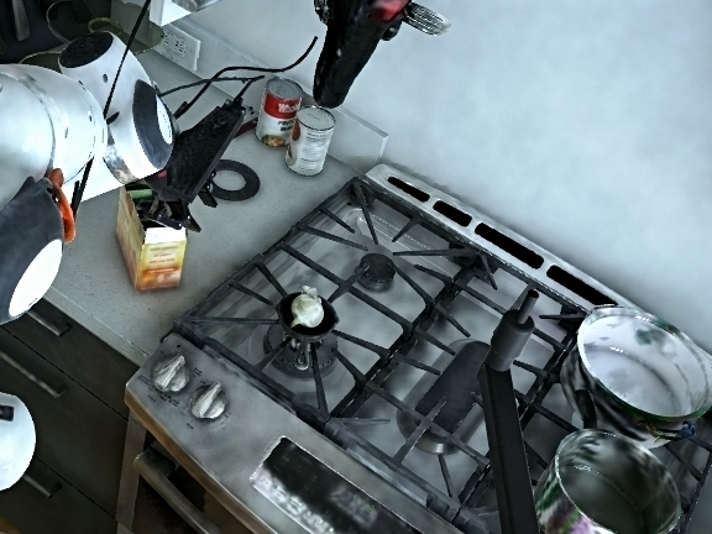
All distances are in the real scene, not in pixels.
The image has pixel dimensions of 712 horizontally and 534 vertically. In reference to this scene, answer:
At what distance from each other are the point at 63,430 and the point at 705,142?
1197 mm

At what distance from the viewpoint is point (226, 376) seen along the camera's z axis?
135.5 cm

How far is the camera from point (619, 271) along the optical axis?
1.66 meters

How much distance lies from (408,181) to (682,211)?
1.609 feet

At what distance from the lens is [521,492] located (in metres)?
0.75

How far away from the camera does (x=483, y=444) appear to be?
4.798 ft

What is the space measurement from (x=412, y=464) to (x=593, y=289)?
485mm

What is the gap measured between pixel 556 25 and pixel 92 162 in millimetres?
904

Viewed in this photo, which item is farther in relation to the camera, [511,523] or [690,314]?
[690,314]

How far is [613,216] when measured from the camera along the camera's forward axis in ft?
5.28

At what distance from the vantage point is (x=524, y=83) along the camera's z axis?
1575 millimetres

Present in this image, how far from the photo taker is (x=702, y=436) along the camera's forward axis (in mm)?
1546

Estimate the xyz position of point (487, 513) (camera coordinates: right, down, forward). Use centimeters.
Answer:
(18.0, 33.6, 128.0)

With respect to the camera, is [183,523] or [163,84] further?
[163,84]

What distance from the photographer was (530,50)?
1540 millimetres

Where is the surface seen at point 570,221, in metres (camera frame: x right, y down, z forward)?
(0.379, -0.080, 1.659)
